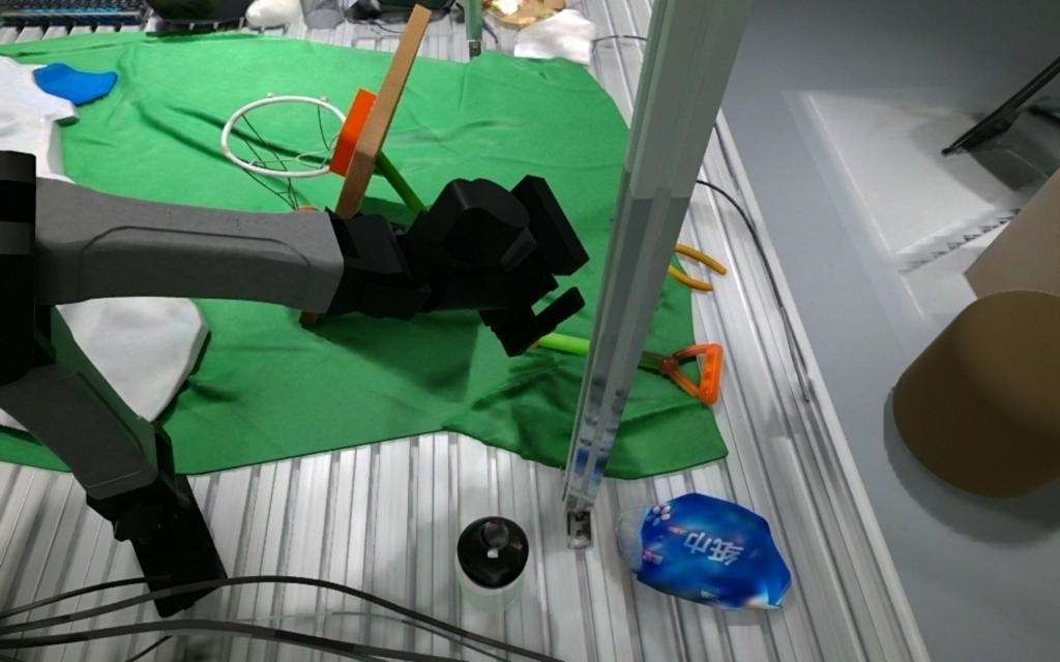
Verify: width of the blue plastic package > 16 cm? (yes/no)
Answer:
No.
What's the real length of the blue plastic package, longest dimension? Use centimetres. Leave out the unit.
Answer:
17.9
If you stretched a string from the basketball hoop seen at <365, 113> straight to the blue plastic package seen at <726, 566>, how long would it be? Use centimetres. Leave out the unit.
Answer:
59.7
